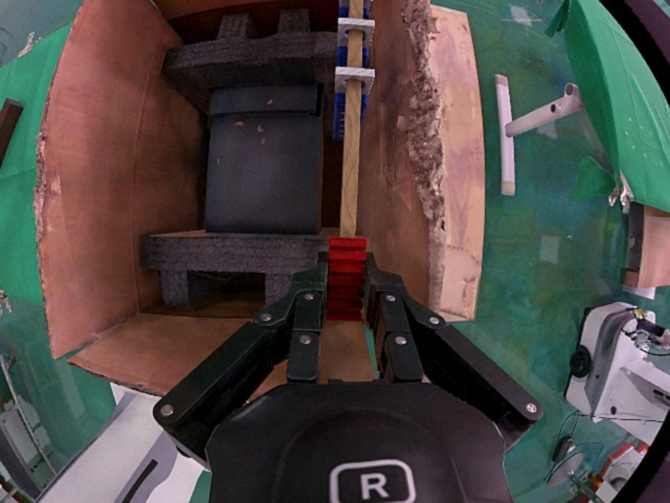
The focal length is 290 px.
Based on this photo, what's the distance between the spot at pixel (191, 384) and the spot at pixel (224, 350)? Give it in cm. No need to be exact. 2 centimeters
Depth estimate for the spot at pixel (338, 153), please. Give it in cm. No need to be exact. 60 centimeters
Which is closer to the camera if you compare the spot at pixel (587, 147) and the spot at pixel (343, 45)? the spot at pixel (343, 45)
